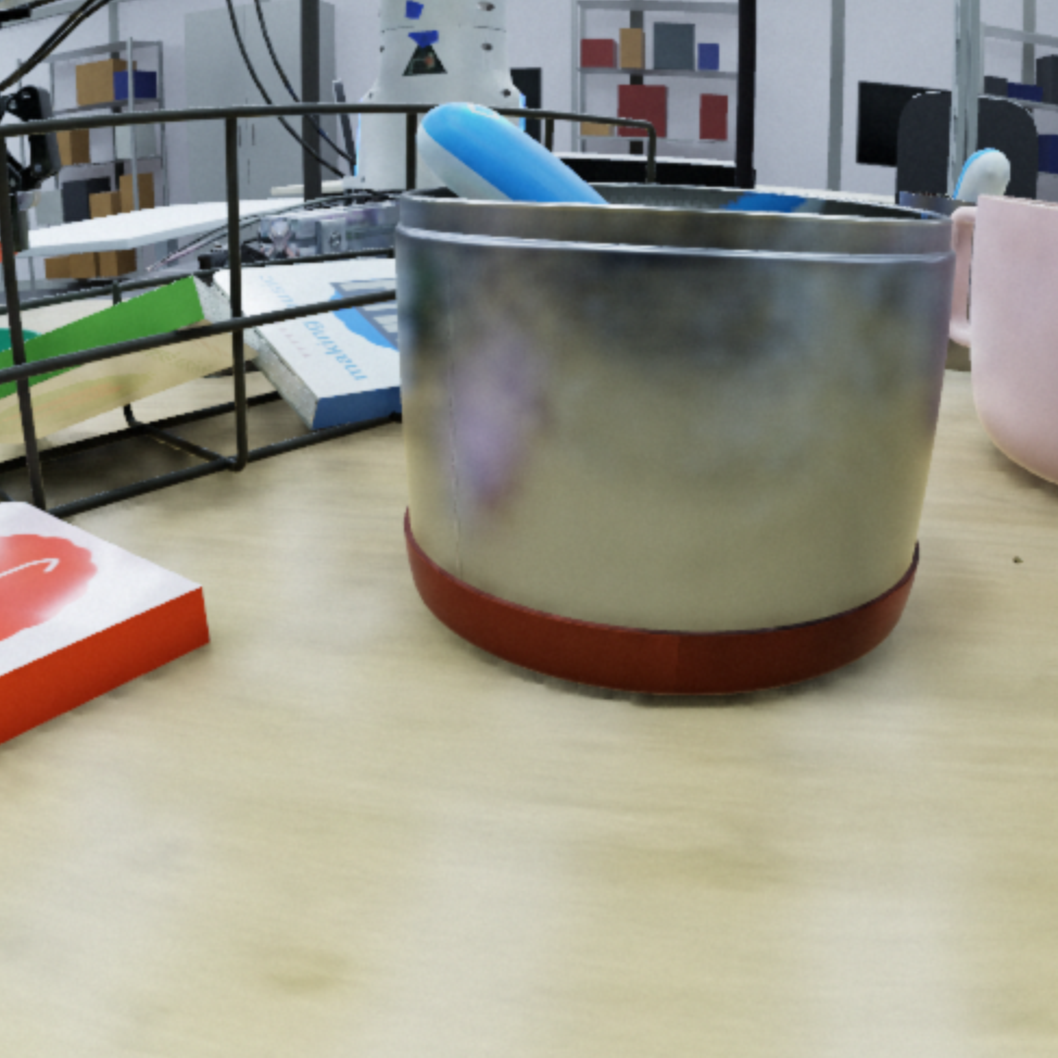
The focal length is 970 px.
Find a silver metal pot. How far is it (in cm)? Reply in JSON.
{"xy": [635, 526], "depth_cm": 15.9}
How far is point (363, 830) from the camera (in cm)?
14.0
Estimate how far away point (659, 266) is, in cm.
14.1
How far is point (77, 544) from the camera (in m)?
0.207
